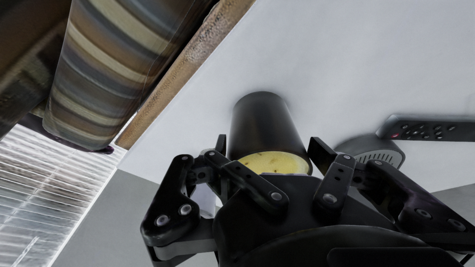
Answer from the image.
how far the point at column 300, row 70 from gripper fingers
A) 4.6 centimetres B) 9.2 centimetres
B) 9.2 centimetres

Along the line the hand is pointing, how far ahead of the fingertips does the black remote control at column 449, row 130 lie?
A) 5.3 centimetres B) 2.8 centimetres
A) 5.3 centimetres

lateral offset of the black remote control at column 449, row 130 from the gripper fingers?
A) 27.5 centimetres right B) 27.5 centimetres left
A) 27.5 centimetres right

Horizontal alignment with the point at column 167, row 80 requires moving which way, left or right?
A) right B) left
B) left

need to line up on the point at column 445, row 15, how much each way
A) 16.3 centimetres left and 11.7 centimetres down B) 16.3 centimetres right and 11.7 centimetres down C) 16.3 centimetres left and 11.7 centimetres up D) 16.3 centimetres right and 11.7 centimetres up
D) 16.3 centimetres right and 11.7 centimetres up

I need the approach-axis distance from the fingertips to the point at column 445, row 15.
A) 1.1 centimetres B) 2.3 centimetres
B) 2.3 centimetres

